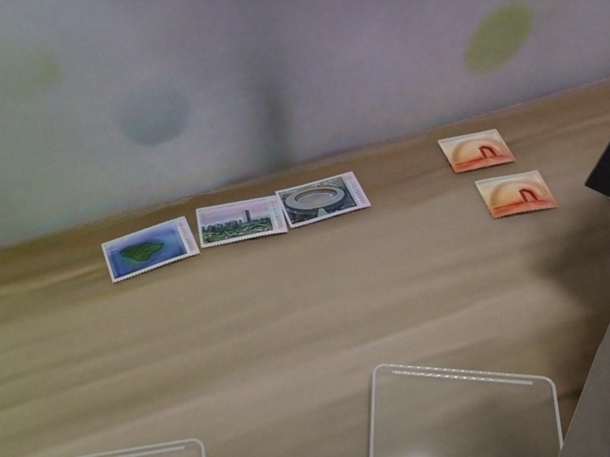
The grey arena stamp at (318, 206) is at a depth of 0.393 m.
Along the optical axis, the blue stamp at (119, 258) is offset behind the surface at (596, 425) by 0.224 m.
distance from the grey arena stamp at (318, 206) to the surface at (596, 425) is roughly 0.258 m
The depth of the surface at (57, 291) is 0.360 m.
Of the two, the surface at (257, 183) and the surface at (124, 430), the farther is the surface at (257, 183).
